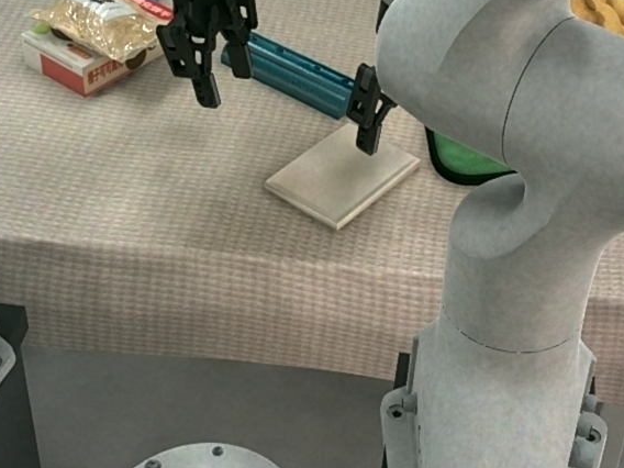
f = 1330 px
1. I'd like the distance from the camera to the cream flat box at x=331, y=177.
1.35 meters.
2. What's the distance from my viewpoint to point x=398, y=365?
1.14 meters from the camera.
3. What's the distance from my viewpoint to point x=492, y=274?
0.92 meters from the camera.
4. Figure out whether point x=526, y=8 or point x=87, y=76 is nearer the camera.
I'd say point x=526, y=8.
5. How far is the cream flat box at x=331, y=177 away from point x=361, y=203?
Close to 0.05 meters.
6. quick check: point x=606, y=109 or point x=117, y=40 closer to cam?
Looks like point x=606, y=109.
